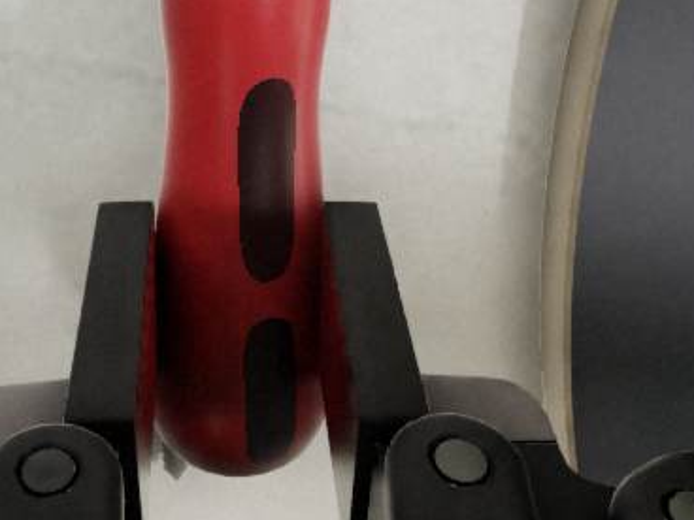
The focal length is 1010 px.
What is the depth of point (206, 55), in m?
0.105
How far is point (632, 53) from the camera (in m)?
0.143
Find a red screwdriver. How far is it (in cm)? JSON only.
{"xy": [225, 390], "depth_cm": 12.6}
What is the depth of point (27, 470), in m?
0.085
